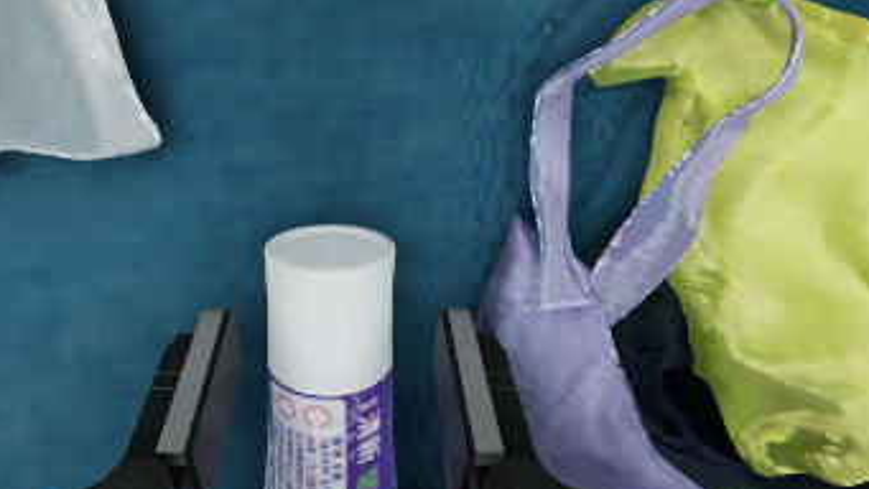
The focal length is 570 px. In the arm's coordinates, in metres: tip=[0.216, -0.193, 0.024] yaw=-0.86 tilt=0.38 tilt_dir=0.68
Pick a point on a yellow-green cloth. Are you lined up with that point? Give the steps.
Yellow-green cloth: at (844, 273)
Going straight down, the gripper lands at: (336, 341)
Error right in the image ≈ 0.120 m
Error up in the image ≈ 0.018 m
Image right, in the arm's axes = (cos(yaw), sin(yaw)) = (cos(-0.86), sin(-0.86)) = (0.652, -0.758)
Image up, in the arm's axes = (-sin(yaw), cos(yaw)) = (0.758, 0.652)
Move = error right · image right + error up · image up = 0.120 · (0.652, -0.758) + 0.018 · (0.758, 0.652) = (0.092, -0.079) m
Goal = tip + move = (0.216, -0.193) + (0.092, -0.079) = (0.308, -0.272) m
Distance to move = √(0.092² + (-0.079)²) = 0.121 m
Lined up (within 0.02 m)? 0.121 ≥ 0.02, so no
